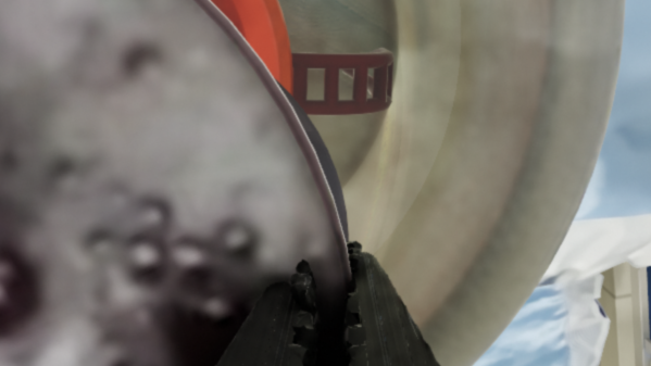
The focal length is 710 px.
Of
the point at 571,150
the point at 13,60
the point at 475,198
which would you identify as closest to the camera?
the point at 13,60

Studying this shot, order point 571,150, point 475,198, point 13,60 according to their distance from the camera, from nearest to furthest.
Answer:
point 13,60 < point 571,150 < point 475,198

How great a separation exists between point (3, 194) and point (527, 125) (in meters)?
0.120

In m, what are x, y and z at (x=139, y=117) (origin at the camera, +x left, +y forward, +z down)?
(0.021, 0.081, -0.007)

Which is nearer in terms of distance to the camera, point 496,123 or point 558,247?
point 558,247

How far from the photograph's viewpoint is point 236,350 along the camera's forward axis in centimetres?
6.9

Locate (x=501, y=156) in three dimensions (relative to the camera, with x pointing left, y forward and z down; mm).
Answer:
(-44, 178, -7)

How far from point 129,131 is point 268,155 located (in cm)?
1.6

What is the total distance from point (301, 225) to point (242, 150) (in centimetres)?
1.1

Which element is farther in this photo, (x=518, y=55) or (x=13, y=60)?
(x=518, y=55)

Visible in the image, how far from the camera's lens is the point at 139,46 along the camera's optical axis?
0.263 feet

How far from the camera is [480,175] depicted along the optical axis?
0.188 m

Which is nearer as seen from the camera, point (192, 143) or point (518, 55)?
point (192, 143)

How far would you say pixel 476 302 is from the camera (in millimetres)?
167

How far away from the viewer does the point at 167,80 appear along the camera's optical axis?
0.081m

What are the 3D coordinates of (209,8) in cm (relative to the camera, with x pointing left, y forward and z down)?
(1.3, 8.0, -2.0)

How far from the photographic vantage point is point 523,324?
729 mm

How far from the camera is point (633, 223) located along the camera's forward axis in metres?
0.374

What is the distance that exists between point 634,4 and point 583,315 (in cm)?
47.4

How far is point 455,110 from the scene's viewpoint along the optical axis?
224 mm

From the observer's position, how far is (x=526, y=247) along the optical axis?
163 mm

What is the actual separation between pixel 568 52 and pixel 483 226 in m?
0.046
